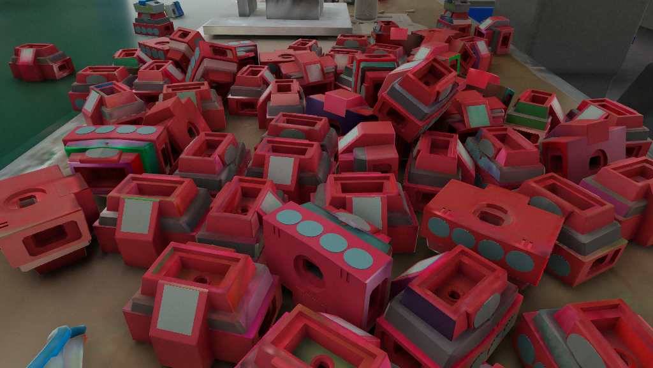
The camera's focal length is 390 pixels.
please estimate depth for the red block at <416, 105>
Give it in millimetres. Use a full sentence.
The red block at <416, 105> lies at roughly 213 millimetres from the camera.
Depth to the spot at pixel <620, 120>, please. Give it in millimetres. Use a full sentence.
The camera is separated from the spot at pixel <620, 120> by 245 millimetres.
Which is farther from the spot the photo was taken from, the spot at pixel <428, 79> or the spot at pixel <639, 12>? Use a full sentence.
Between the spot at pixel <428, 79> and the spot at pixel <639, 12>, the object deeper in the scene is the spot at pixel <639, 12>.
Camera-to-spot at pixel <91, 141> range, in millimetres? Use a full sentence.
The camera is separated from the spot at pixel <91, 141> by 200 millimetres.
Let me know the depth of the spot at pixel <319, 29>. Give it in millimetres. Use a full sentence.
The spot at pixel <319, 29> lies at roughly 521 millimetres from the camera.
